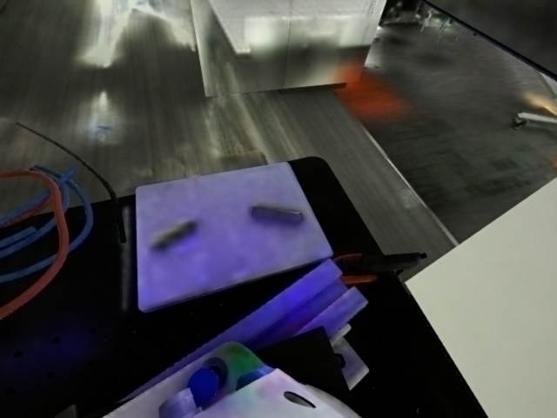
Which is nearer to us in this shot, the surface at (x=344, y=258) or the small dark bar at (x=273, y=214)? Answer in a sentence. I'd say the surface at (x=344, y=258).
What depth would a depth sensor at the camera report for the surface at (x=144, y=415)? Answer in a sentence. I'd estimate 12.7 cm.
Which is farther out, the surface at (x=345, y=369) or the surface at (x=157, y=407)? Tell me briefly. Probably the surface at (x=345, y=369).
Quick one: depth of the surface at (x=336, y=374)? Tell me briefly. Estimated at 14.9 cm.
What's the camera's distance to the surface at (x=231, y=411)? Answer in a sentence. Its depth is about 6.9 cm.
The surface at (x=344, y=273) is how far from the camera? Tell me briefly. 25.3 cm from the camera.
